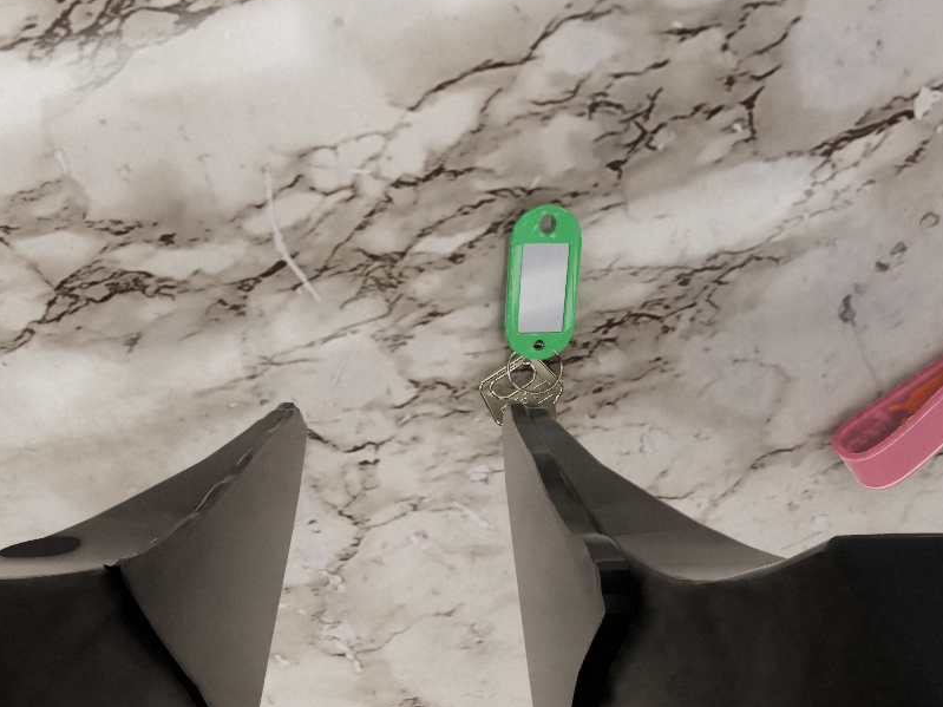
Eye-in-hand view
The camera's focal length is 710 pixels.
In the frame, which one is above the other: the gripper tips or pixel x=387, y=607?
the gripper tips

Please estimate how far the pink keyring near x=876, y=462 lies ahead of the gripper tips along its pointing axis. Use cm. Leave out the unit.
3.6

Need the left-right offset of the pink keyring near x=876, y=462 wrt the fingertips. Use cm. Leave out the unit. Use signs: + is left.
-15.1

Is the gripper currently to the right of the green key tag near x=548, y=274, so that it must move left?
no

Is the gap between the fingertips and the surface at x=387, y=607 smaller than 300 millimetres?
yes

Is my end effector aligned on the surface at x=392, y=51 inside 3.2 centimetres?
yes

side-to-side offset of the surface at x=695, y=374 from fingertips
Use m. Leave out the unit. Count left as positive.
-0.094

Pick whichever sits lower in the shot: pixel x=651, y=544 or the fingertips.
pixel x=651, y=544

